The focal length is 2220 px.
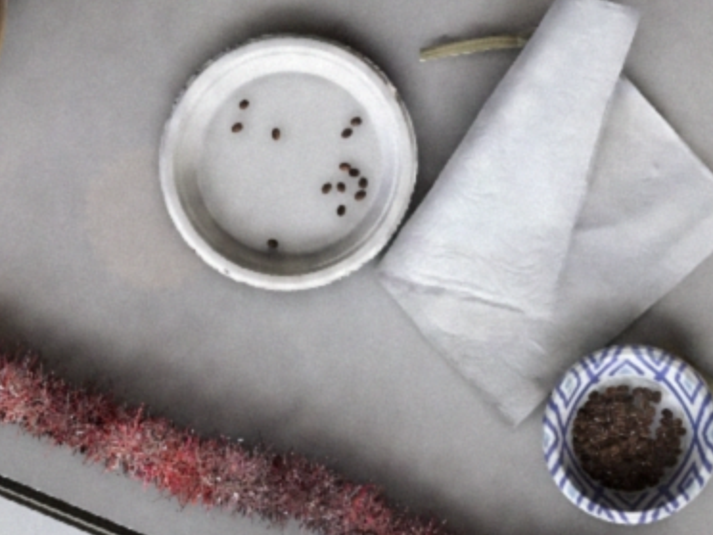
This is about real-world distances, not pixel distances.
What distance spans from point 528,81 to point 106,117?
0.375 metres

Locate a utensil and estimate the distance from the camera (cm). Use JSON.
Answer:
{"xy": [453, 50], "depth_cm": 192.9}

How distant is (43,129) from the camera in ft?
6.439

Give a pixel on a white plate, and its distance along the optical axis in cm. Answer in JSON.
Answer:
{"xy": [211, 196], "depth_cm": 194.6}

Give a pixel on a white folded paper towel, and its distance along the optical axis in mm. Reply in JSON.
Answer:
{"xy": [528, 250], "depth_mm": 1910}

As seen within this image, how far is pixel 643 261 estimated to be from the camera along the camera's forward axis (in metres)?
1.914

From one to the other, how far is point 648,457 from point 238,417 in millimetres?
358

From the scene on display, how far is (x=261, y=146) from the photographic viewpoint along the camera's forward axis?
1945 mm

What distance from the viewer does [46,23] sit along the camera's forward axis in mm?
1967

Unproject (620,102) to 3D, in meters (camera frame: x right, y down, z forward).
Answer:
(0.229, -0.143, 1.918)

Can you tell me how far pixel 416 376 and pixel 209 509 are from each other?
0.701 feet

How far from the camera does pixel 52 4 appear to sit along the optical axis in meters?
1.967

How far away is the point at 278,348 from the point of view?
1937 mm

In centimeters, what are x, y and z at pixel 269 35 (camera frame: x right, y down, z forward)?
(-7.6, -20.2, 193.4)

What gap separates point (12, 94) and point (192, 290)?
0.773 ft

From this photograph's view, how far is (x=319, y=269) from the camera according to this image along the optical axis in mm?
1916

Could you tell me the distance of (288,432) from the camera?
1.933 meters
